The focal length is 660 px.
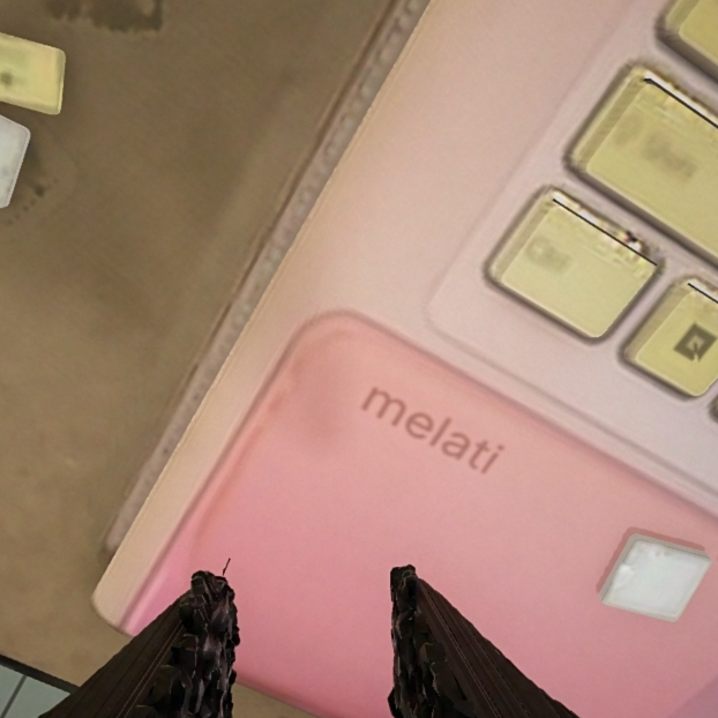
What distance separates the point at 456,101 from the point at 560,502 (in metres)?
0.070

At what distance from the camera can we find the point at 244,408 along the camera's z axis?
10.9 centimetres

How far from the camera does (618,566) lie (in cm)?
12.1

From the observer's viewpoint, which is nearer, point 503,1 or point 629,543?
point 503,1

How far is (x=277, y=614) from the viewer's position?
0.418 feet

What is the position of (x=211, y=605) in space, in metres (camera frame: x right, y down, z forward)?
(-0.018, 0.030, 0.078)

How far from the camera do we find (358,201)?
0.313 ft

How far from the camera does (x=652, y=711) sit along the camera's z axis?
0.139m

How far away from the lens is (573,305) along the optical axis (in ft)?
0.329

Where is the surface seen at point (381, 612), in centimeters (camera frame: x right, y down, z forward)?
(0.4, 4.9, 12.7)

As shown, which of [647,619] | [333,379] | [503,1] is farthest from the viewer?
[647,619]

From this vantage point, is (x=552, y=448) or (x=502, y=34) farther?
(x=552, y=448)

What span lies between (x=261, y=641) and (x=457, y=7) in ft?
0.380

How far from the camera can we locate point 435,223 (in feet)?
0.318

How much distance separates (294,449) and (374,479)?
15 mm

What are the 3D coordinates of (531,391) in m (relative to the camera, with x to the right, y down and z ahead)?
(0.028, 0.005, 0.108)

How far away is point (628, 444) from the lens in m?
0.113

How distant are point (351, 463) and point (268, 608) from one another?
0.037m

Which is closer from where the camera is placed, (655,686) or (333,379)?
(333,379)

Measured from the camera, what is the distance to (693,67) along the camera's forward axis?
0.291 feet

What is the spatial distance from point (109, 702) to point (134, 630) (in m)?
0.082

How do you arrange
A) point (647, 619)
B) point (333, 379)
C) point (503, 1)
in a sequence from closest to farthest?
point (503, 1) → point (333, 379) → point (647, 619)

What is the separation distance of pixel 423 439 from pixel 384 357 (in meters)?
0.017
